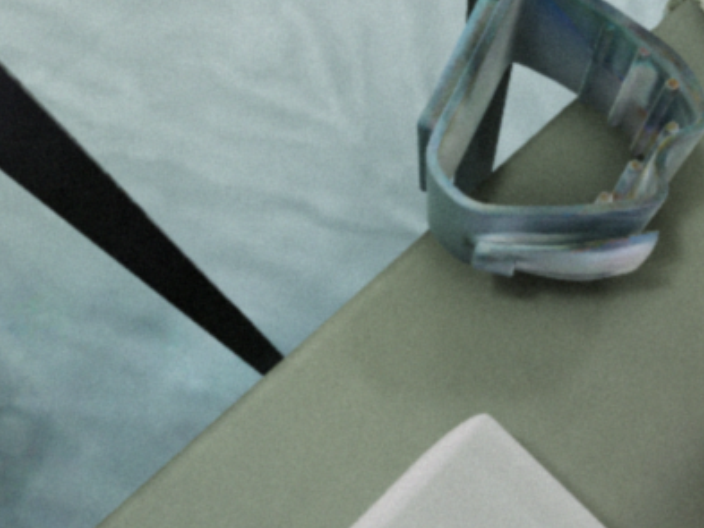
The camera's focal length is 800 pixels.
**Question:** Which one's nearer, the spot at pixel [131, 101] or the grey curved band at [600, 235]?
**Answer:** Checking the spot at pixel [131, 101] against the grey curved band at [600, 235], the one with less depth is the grey curved band at [600, 235].

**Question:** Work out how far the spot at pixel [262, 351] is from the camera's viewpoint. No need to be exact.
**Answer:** The distance between the lens and the spot at pixel [262, 351] is 47in.

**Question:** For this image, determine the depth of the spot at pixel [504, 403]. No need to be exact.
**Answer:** Looking through the camera, the spot at pixel [504, 403] is about 6in away.

